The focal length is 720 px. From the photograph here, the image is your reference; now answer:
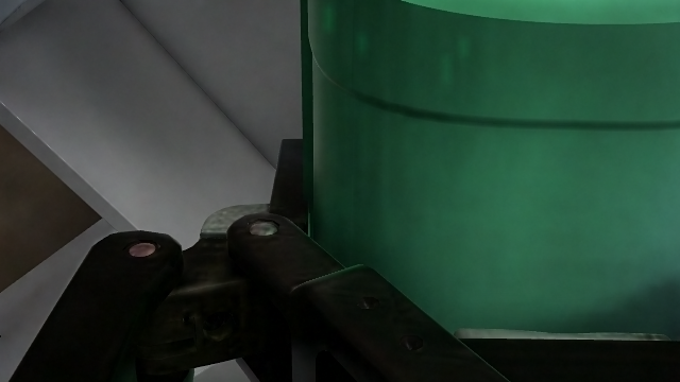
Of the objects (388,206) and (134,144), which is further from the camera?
(134,144)

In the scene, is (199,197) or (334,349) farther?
(199,197)

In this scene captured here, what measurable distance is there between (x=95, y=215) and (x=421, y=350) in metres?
0.815

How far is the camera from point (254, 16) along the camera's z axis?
592 millimetres

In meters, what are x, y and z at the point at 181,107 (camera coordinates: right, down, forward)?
(-0.127, -0.067, 0.575)

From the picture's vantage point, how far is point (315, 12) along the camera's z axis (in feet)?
0.346

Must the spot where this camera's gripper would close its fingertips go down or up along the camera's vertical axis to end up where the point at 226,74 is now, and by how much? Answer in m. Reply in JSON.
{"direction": "up", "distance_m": 0.094}

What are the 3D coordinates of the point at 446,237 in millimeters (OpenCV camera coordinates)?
(16, 7, 106)

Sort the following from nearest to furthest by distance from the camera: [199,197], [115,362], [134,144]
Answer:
[115,362], [134,144], [199,197]

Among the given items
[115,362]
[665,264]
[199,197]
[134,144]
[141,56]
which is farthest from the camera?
[141,56]

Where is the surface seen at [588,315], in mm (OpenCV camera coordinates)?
(39, 19, 112)

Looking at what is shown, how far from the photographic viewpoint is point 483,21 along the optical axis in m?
0.090

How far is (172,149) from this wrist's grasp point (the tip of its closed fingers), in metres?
0.390

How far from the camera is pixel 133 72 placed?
0.542 meters

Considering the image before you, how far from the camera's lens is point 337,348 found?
89 millimetres

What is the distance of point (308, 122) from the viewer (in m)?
0.123

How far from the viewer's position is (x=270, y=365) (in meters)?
0.121

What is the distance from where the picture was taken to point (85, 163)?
431 millimetres

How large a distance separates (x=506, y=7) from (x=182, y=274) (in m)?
0.062

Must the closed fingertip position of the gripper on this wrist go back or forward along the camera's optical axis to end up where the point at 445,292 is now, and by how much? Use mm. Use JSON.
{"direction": "back", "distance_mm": 59}

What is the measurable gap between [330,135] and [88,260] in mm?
41

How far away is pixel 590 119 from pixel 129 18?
546mm

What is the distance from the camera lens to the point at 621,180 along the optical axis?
10.1 cm

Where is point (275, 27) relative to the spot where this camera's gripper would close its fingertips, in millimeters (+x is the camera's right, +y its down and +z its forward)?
(-84, -130, 427)

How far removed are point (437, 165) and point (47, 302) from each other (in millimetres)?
583

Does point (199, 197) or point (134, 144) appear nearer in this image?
point (134, 144)

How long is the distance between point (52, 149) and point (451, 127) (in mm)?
364
